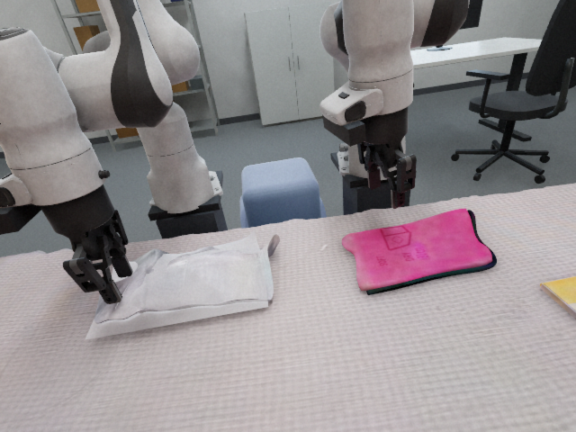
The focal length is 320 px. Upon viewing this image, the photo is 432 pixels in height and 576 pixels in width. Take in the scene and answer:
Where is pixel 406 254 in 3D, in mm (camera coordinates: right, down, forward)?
(205, 66, 561)

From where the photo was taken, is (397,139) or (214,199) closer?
(397,139)

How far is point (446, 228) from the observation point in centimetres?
59.0

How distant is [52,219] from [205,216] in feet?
1.328

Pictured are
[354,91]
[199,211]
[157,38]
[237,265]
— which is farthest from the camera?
[199,211]

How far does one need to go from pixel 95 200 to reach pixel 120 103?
0.124m

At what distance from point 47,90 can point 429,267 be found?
56.2 centimetres

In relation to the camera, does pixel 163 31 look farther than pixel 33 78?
Yes

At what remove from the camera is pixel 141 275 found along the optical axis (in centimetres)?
52.8

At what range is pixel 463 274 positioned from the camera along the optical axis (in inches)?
20.44

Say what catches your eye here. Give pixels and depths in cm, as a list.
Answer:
- pink cloth (445, 248): 55.4 cm
- translucent plastic bag (175, 292): 49.6 cm

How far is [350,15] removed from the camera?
1.297ft

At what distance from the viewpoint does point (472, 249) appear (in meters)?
0.549

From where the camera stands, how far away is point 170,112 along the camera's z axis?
0.694m

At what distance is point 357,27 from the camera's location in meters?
0.395

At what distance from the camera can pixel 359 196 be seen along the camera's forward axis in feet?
2.686

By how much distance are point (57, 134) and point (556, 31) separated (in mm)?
2260

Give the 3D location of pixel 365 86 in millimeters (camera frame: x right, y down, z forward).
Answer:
(104, -173, 433)
